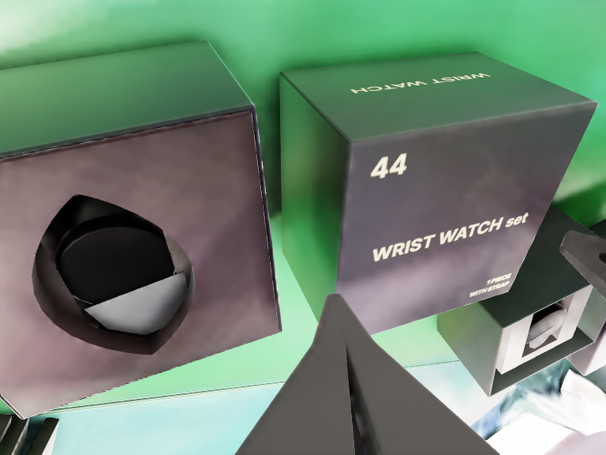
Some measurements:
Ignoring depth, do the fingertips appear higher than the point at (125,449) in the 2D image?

yes

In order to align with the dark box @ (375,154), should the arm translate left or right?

right

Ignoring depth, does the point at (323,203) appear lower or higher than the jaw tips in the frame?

higher

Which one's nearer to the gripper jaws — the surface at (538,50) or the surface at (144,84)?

the surface at (144,84)

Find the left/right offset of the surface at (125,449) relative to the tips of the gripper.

left 5.2 inches

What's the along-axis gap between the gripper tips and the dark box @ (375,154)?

0.6 inches

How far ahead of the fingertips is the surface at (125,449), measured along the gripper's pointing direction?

2.2 inches

